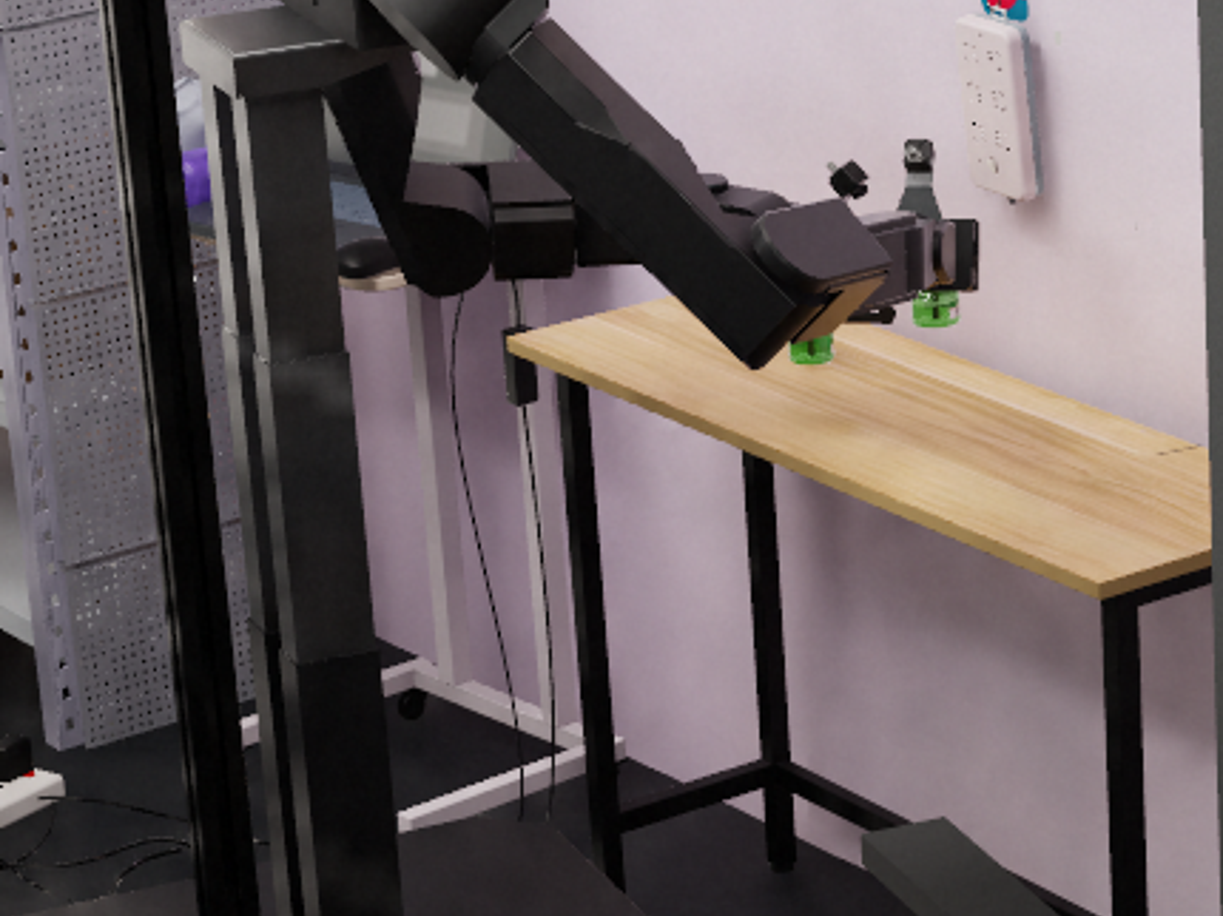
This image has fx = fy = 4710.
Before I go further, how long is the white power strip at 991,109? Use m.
0.19 m.
